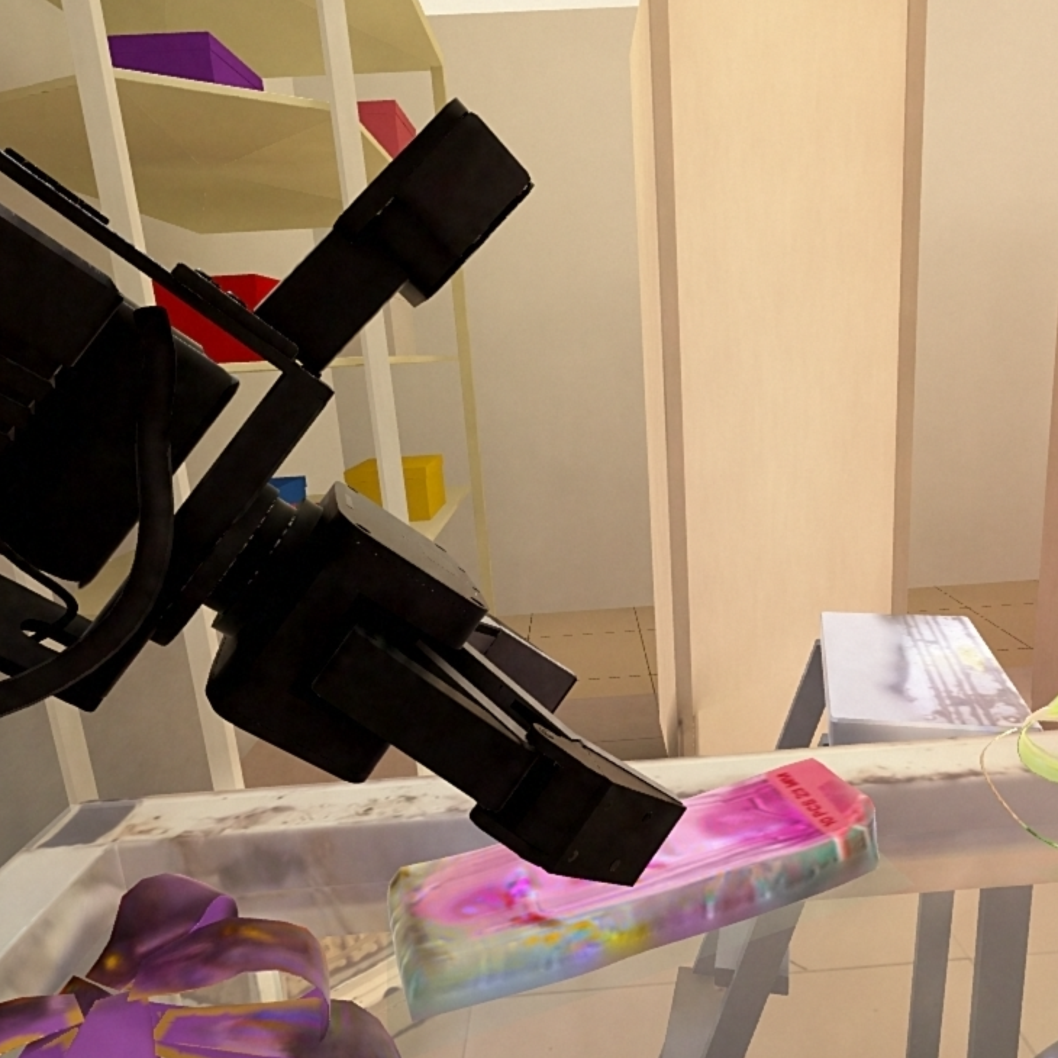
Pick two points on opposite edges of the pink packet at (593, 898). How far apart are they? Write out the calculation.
Actual size ≈ 17.2 cm
Opposite edges: (387, 969), (872, 802)
Size in pixels = √((872 - 387)² + (969 - 802)²) = 513 px
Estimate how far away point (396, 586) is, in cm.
18.6
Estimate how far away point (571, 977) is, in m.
0.229
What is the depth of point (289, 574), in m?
0.189
